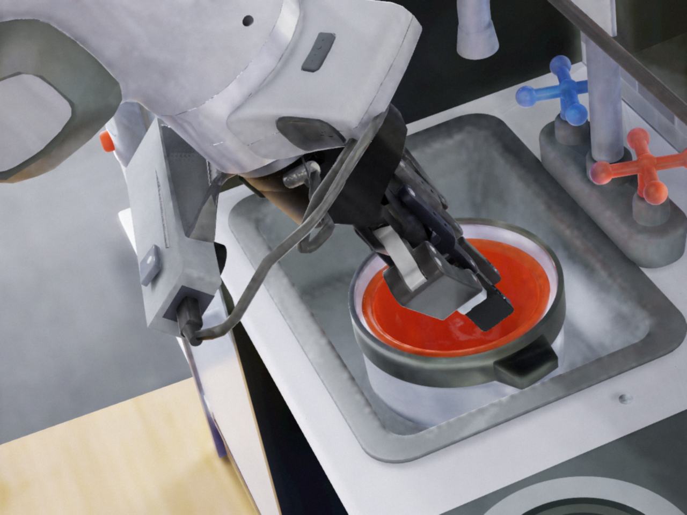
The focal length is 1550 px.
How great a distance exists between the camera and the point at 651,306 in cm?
83.8

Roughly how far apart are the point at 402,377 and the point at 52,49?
0.30 m

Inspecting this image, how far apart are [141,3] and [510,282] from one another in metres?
0.35

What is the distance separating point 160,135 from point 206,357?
54.5 cm

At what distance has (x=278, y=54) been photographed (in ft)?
2.24

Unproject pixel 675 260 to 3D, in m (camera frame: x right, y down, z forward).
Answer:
(0.185, 0.002, 0.865)

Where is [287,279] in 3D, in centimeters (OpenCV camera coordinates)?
(-3.2, 1.3, 90.3)

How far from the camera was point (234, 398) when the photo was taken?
1212 millimetres

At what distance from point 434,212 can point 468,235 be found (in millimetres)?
160

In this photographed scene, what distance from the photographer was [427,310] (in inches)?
30.14

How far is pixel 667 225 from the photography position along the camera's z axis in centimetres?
85.6

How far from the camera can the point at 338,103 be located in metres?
0.66

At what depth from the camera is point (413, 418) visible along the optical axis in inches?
35.02

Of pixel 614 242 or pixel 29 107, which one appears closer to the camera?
pixel 29 107

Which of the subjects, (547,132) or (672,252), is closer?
(672,252)

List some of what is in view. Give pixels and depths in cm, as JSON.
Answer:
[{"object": "blue cross-shaped tap handle", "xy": [569, 110], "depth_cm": 88.7}, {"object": "red cross-shaped knob", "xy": [607, 170], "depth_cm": 84.0}]

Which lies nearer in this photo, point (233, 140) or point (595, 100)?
point (233, 140)

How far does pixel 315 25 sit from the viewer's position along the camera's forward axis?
690 mm
